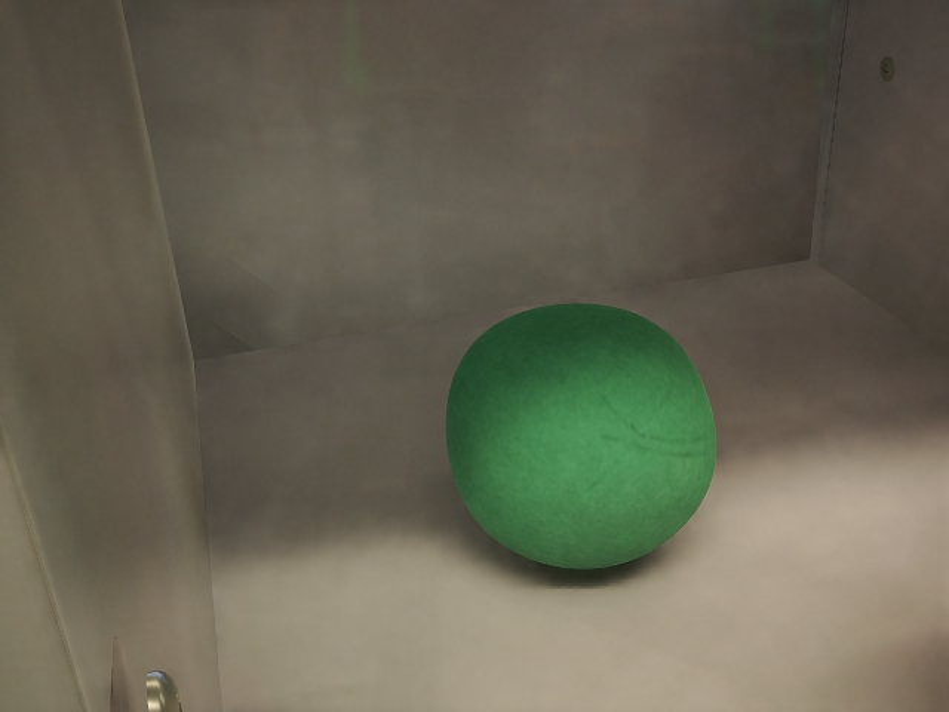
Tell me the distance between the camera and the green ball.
Roughly 9.0 inches from the viewpoint.
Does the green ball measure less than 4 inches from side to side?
yes
